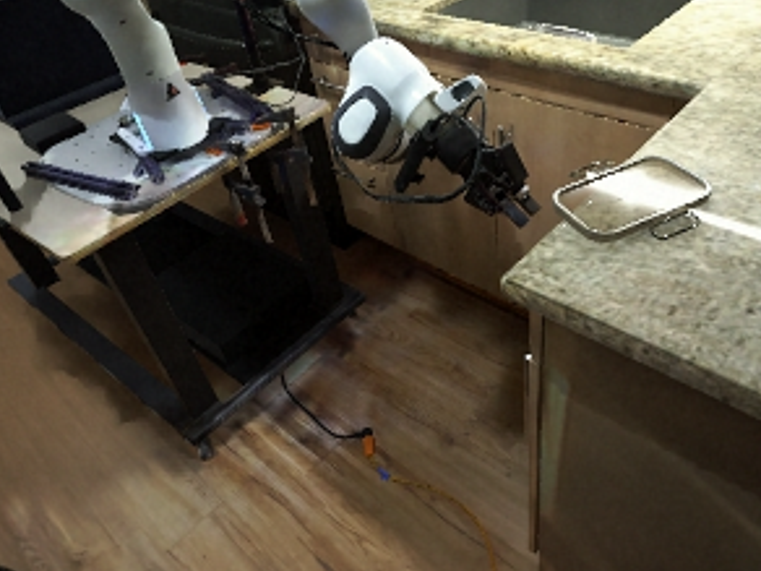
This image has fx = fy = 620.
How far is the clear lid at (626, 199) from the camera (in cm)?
76.4
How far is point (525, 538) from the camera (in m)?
1.373
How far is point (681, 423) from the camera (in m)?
0.725
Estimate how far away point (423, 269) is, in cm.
209.3
